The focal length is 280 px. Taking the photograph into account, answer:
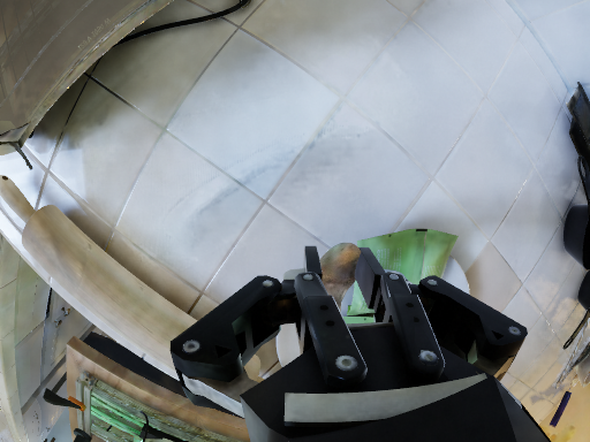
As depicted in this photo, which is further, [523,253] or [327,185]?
[523,253]

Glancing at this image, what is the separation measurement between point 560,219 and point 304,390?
41.9cm

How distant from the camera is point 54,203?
224 mm

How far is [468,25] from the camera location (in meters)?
0.198

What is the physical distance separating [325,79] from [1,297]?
58.0 centimetres

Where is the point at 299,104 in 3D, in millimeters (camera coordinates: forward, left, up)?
(217, -3, 97)

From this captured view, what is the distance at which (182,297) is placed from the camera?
257mm

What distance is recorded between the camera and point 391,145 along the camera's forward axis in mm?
229

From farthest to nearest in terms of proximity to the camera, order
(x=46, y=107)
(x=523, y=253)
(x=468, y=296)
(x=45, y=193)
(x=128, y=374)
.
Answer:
(x=128, y=374) > (x=523, y=253) > (x=45, y=193) > (x=46, y=107) > (x=468, y=296)

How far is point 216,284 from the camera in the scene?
254mm

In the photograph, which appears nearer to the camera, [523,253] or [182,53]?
[182,53]

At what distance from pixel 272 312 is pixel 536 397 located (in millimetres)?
748

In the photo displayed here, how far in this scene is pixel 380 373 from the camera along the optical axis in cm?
7.1

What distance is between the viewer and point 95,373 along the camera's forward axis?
0.403 metres

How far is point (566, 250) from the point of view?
26.8 centimetres

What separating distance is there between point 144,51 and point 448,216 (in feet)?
1.096

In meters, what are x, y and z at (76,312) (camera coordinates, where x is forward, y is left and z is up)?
(0.712, 0.755, -0.317)
